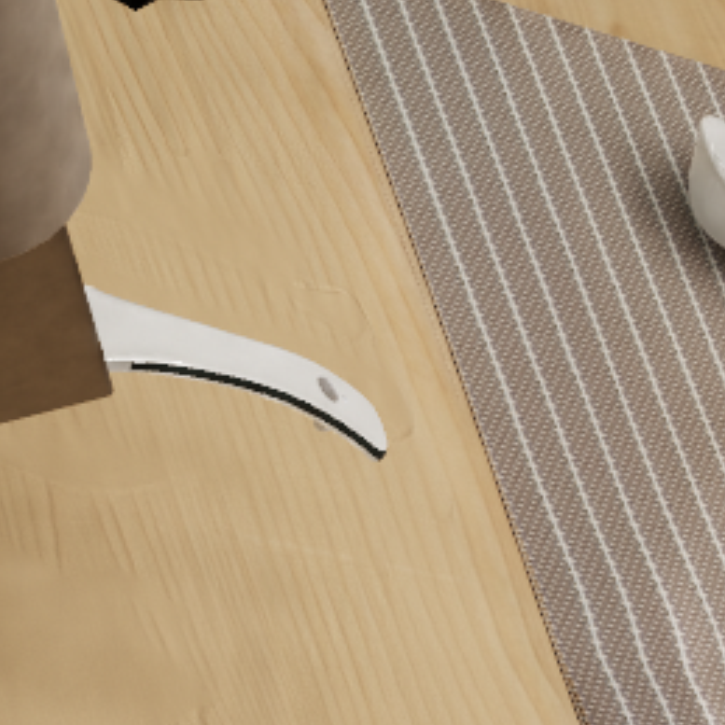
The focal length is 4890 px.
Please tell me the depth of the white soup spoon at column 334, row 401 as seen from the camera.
roughly 98.0 centimetres
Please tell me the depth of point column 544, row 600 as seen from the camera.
roughly 108.3 centimetres
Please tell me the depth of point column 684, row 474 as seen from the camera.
roughly 114.8 centimetres
